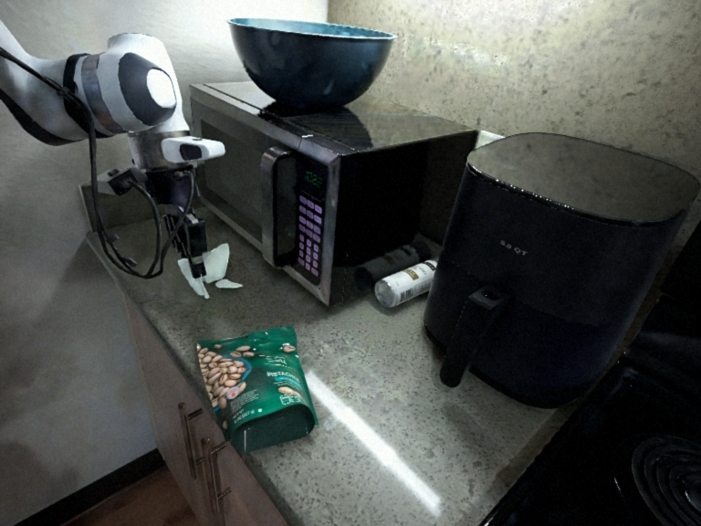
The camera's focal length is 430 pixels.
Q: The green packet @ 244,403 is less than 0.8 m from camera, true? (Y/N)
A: Y
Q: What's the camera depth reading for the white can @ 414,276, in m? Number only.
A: 0.755
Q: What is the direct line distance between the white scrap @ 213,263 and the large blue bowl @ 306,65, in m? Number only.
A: 0.359
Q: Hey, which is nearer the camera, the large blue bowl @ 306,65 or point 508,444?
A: point 508,444
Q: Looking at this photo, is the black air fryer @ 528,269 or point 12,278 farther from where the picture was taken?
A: point 12,278
